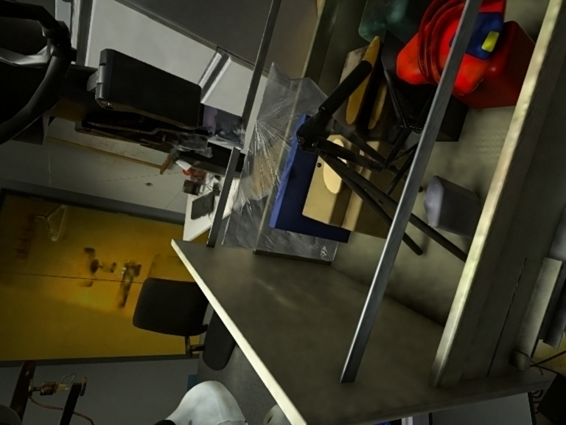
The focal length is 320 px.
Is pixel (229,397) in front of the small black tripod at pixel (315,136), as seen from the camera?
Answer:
No.
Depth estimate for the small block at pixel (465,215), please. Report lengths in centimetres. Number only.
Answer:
36.2
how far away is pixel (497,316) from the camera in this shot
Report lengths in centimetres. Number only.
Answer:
26.6
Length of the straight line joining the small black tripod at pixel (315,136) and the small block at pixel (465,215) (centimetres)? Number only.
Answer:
19.6
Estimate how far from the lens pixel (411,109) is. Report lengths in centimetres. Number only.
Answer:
39.3
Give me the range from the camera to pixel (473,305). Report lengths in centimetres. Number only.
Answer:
23.2
